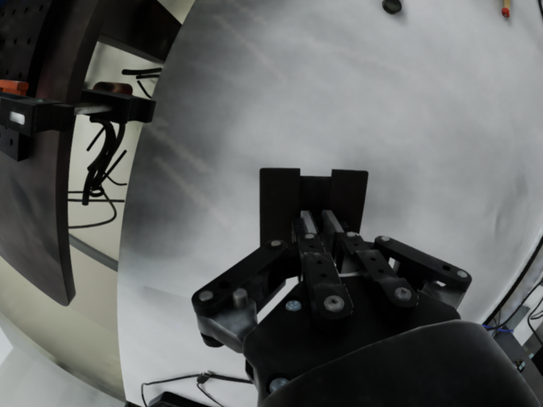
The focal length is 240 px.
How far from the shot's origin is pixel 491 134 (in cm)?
19.8

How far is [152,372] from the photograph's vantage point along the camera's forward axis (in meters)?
0.350

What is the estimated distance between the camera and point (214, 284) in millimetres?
89

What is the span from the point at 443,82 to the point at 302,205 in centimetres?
20.7

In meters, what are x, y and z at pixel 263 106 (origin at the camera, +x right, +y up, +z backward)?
(-0.007, 0.085, -0.194)

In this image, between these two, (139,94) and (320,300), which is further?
(139,94)

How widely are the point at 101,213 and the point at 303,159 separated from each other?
4.041 ft

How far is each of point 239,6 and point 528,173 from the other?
1.523 feet

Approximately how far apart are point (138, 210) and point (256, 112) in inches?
6.24

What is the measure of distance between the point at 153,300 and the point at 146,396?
431mm

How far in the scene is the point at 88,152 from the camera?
0.906 meters

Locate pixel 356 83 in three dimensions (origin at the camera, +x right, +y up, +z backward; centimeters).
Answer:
(7.7, 10.8, -18.7)

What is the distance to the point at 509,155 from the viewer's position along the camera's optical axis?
20.7 centimetres

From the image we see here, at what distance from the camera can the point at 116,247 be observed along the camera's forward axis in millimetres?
1093

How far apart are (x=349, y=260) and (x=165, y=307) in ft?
0.886

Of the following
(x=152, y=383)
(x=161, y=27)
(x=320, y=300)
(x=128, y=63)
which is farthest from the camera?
(x=128, y=63)

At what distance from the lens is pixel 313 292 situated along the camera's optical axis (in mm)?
76

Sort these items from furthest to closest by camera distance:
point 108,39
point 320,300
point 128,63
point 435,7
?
point 128,63 → point 108,39 → point 435,7 → point 320,300

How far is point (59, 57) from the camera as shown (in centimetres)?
9.0

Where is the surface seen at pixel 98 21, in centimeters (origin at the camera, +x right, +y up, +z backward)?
(-11.3, 11.9, -9.1)

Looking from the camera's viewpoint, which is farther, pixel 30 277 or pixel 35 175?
pixel 30 277

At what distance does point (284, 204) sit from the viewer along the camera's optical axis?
0.167 meters
